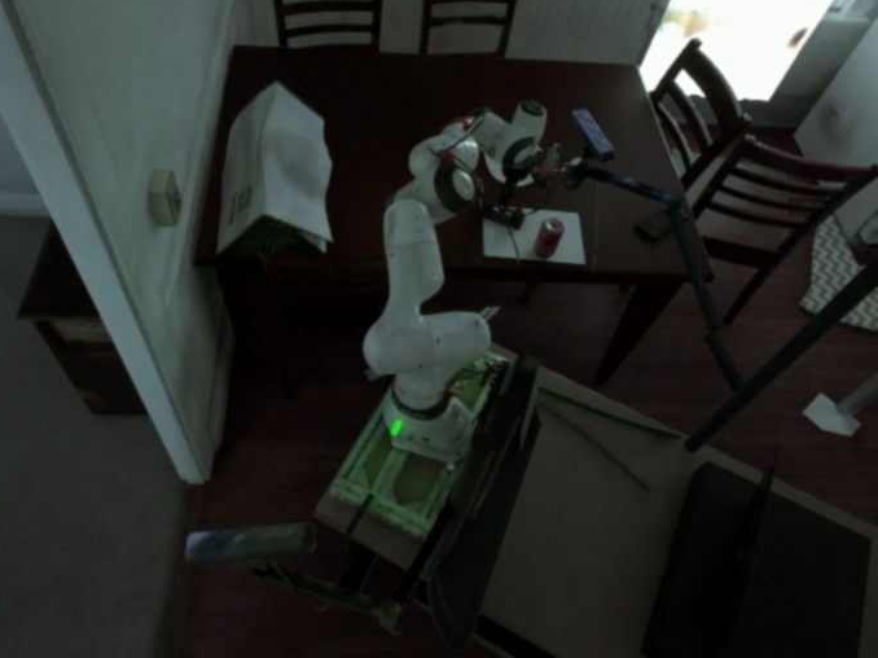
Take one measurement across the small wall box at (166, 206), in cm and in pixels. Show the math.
True size ≈ 13.7 cm
Edge pixels: (157, 169), (172, 227)
Size in pixels = √((172 - 157)² + (227 - 169)²) = 60 px
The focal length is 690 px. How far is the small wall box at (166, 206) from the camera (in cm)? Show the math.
Depth = focal length · true size / size in pixels = 690 · 13.7 / 60 = 157.6 cm
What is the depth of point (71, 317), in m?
1.920
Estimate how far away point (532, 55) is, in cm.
326.9
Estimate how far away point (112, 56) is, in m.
1.276
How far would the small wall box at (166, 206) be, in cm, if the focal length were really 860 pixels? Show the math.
Depth = focal length · true size / size in pixels = 860 · 13.7 / 60 = 196.4 cm
